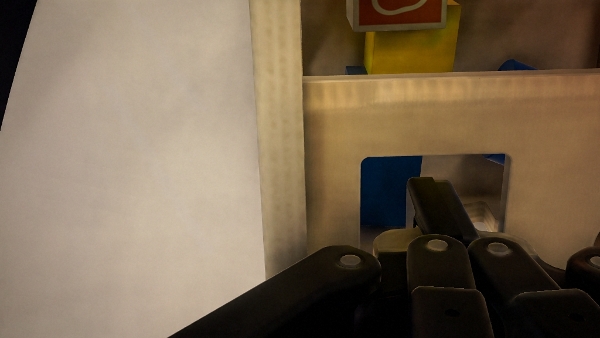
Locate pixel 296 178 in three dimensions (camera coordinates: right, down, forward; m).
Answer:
(-0.001, 0.002, 0.135)

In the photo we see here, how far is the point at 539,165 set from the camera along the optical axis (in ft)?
0.480

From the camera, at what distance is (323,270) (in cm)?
11.8

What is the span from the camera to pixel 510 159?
146 millimetres

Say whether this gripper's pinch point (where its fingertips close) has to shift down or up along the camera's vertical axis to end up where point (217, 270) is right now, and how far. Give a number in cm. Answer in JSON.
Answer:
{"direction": "down", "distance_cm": 3.9}

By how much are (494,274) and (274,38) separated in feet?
0.202

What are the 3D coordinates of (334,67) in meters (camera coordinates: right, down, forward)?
(0.014, -0.042, 0.256)

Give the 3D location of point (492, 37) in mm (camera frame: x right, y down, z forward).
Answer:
(77, -53, 252)

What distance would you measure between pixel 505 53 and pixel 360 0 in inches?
3.63

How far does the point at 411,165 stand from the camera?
241mm

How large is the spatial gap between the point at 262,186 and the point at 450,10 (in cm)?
11.8

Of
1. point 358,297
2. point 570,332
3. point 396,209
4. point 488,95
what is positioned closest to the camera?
point 570,332

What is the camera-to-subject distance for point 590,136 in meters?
0.143

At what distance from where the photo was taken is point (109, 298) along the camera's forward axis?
0.315 m

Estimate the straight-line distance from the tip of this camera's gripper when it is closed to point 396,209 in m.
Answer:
0.076

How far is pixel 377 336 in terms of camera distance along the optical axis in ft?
0.404

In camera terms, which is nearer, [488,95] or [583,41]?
[488,95]

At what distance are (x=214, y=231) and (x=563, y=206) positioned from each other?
18.4 centimetres

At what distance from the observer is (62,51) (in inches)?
10.52

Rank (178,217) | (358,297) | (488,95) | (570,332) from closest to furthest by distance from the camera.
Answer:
1. (570,332)
2. (358,297)
3. (488,95)
4. (178,217)

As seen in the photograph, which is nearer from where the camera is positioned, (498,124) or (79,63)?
(498,124)

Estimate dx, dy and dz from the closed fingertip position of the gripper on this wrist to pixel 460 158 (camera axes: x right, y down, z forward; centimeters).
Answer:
(3.5, -1.6, 9.9)

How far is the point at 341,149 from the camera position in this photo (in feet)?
0.475

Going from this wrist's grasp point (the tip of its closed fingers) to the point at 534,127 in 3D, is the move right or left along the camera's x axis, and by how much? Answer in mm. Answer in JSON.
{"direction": "right", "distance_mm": 19}

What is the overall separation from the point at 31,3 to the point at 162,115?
0.835 meters

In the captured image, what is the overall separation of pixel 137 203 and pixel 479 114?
195 millimetres

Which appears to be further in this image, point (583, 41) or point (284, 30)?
point (583, 41)
